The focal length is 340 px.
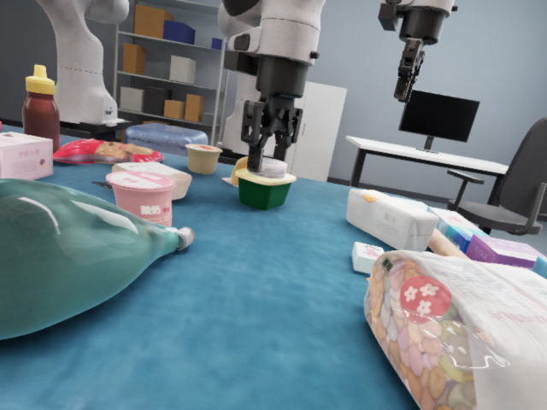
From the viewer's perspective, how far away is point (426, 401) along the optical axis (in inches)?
7.92

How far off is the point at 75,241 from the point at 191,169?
0.51 meters

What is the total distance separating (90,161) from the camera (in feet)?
2.06

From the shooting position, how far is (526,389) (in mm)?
172

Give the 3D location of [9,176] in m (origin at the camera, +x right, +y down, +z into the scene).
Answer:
(-0.348, -0.038, 0.452)

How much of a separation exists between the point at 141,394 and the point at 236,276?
152mm

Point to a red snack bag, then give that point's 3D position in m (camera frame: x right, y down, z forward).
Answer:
(107, 151), at (-0.314, -0.101, 0.647)

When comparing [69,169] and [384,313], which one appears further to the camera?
[69,169]

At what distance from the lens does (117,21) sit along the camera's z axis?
98.3cm

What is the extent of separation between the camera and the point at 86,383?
0.19m

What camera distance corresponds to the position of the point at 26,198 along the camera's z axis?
19.4 cm

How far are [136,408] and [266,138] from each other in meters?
0.40

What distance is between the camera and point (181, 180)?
49.9cm

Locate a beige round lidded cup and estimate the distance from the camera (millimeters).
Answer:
[199,154], 685 millimeters

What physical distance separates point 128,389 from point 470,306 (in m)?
0.20

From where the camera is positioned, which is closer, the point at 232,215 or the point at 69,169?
the point at 232,215

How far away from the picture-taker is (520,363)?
6.76 inches

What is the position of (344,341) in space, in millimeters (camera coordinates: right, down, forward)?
(56, 107, 268)

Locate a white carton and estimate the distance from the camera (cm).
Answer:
(402, 219), 46.2 cm
